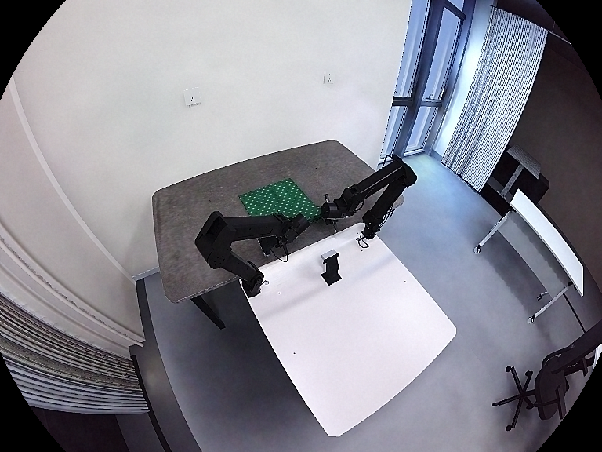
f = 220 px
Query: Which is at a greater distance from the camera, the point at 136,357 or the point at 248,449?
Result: the point at 136,357
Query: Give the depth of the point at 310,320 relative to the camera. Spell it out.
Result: thirty inches
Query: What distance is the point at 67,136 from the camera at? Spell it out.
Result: twenty-five inches
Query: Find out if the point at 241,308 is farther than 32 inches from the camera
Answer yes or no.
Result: yes
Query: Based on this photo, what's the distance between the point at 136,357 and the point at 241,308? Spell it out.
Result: thirty-seven inches
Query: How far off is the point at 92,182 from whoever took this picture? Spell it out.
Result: thirty-five inches
